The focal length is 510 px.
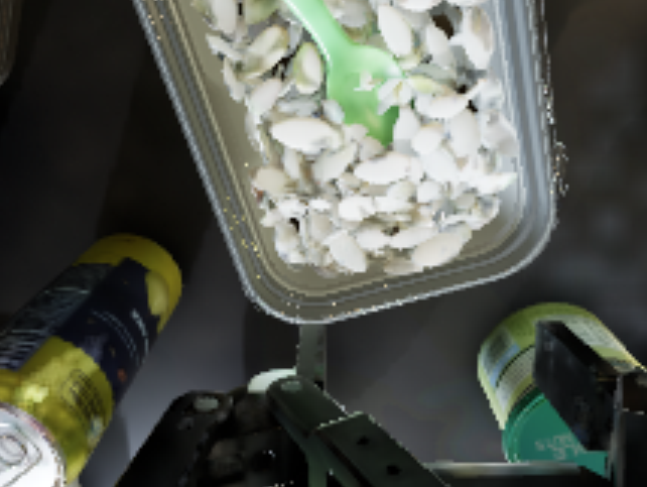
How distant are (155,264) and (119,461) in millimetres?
174

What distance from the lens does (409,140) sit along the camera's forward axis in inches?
8.75

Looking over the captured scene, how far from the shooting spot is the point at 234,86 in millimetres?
222

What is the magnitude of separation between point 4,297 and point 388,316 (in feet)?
0.765

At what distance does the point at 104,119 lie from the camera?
269 millimetres

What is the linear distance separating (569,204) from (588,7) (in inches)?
3.94

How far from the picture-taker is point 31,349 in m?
0.183

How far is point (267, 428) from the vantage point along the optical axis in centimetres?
11.0

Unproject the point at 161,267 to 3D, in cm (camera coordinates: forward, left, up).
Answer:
(27.6, 8.7, -1.3)

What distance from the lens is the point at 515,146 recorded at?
0.693 ft

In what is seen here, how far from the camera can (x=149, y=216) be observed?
0.289 m

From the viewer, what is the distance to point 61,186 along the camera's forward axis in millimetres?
283

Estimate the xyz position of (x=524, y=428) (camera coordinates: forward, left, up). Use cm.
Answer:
(25.9, -10.5, -9.5)
